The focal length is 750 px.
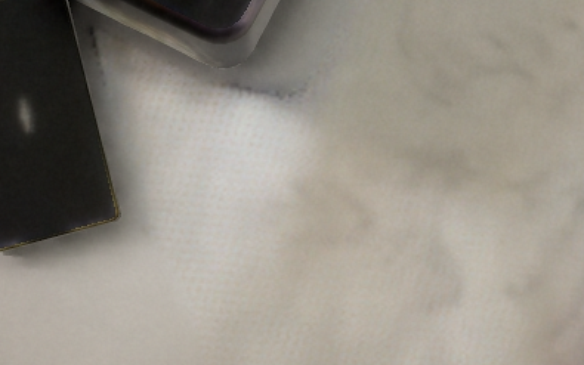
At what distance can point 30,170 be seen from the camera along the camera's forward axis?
0.540 ft

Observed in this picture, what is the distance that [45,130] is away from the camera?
0.166 metres

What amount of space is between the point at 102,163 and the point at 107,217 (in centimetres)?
1.2

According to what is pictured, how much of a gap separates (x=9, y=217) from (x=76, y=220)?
15mm

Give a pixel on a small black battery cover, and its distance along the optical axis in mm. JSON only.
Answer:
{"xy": [27, 53], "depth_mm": 168}

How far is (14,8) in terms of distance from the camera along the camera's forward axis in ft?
0.554

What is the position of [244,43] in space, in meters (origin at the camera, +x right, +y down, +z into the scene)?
(-0.010, -0.029, 0.155)

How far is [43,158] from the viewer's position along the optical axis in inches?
6.50

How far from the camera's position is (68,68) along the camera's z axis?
0.168 m

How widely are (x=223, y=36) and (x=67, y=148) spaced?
0.154 feet

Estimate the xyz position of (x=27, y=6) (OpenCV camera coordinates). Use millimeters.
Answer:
(-61, -41, 169)

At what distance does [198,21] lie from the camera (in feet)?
0.476

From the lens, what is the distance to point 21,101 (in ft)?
0.546

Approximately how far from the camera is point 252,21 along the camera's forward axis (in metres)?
0.148

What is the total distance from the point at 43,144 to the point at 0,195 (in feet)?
0.049
